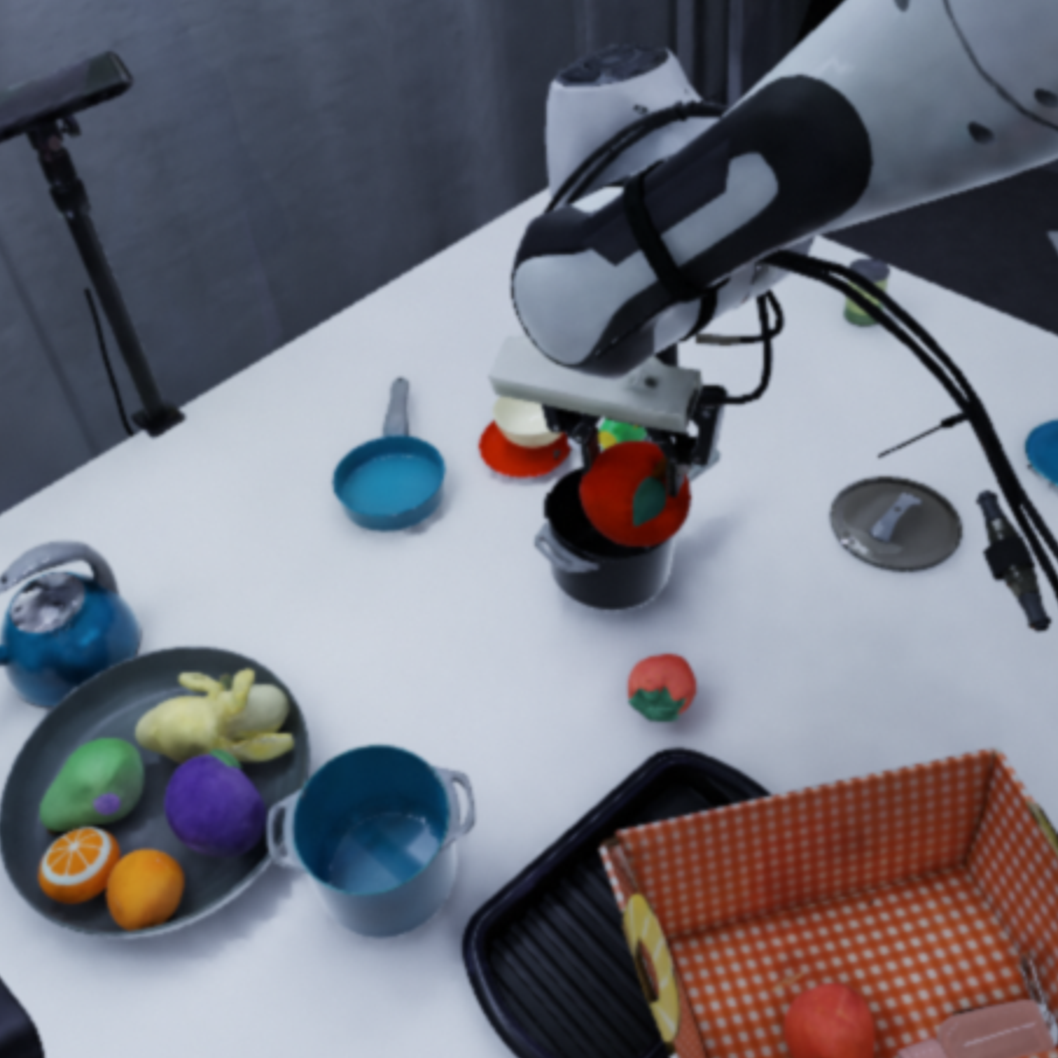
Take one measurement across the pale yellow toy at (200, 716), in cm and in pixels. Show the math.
Physical size ~ 11.6 cm
Endpoints: (142, 719), (287, 714)
Size in the image = sqrt((287 - 142)**2 + (719 - 714)**2) = 145 px
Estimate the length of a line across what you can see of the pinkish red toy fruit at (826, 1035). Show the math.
Physical size ~ 5.0 cm
Endpoints: (784, 1035), (872, 1035)
Size in the image = 872 - 784 = 88 px
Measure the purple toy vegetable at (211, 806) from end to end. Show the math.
Physical size ~ 8.1 cm
Endpoints: (183, 763), (242, 852)
Size in the image = sqrt((242 - 183)**2 + (852 - 763)**2) = 107 px
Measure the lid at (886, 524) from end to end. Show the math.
Physical size ~ 11.2 cm
Endpoints: (831, 524), (961, 524)
Size in the image = 961 - 831 = 130 px
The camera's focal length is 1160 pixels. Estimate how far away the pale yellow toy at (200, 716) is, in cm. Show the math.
Depth = focal length * physical size / size in the image = 1160 * 11.6 / 145 = 92.8 cm
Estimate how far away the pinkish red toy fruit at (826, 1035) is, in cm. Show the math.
Depth = focal length * physical size / size in the image = 1160 * 5.0 / 88 = 65.9 cm
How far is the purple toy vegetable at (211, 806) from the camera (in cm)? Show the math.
Depth = focal length * physical size / size in the image = 1160 * 8.1 / 107 = 87.8 cm
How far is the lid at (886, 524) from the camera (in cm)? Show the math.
Depth = focal length * physical size / size in the image = 1160 * 11.2 / 130 = 99.9 cm
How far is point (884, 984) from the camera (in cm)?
73.2
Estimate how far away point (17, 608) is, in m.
1.019
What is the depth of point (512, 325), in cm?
135.0
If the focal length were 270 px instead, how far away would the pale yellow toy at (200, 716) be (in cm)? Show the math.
Depth = focal length * physical size / size in the image = 270 * 11.6 / 145 = 21.6 cm
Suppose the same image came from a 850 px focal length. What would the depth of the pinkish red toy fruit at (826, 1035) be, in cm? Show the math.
Depth = focal length * physical size / size in the image = 850 * 5.0 / 88 = 48.3 cm
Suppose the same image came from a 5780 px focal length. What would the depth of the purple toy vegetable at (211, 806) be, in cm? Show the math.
Depth = focal length * physical size / size in the image = 5780 * 8.1 / 107 = 437.6 cm
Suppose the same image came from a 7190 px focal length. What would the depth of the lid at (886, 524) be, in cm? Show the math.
Depth = focal length * physical size / size in the image = 7190 * 11.2 / 130 = 619.4 cm
